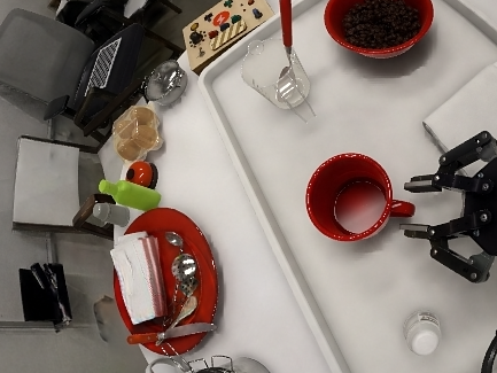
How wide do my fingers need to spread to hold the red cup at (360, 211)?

0.090 m

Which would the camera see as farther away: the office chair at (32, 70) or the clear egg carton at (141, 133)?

the office chair

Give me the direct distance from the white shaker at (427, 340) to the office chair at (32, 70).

1.770 m

